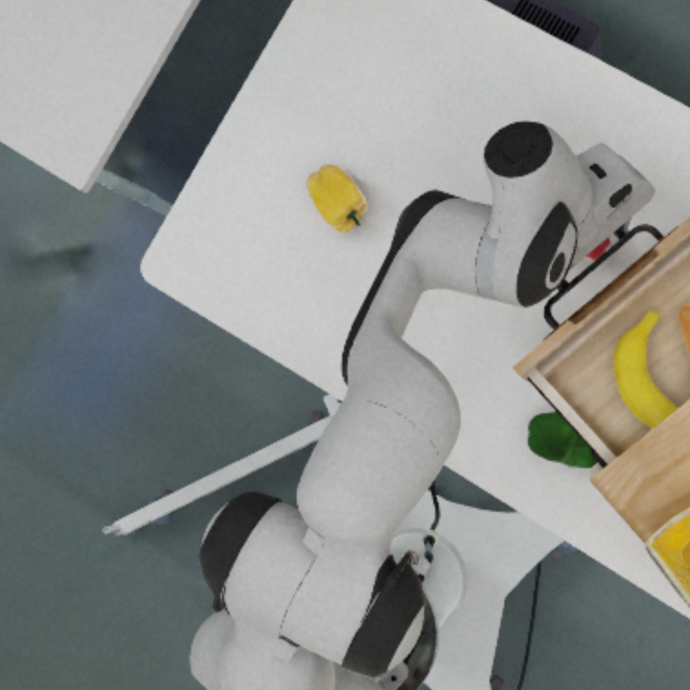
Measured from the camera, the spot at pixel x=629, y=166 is 4.5 ft away.
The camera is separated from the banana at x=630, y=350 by 4.9 ft.
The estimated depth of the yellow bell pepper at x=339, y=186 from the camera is 5.8 ft.
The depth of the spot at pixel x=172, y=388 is 8.7 ft.
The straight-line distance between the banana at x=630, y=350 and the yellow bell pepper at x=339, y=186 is 1.6 ft.
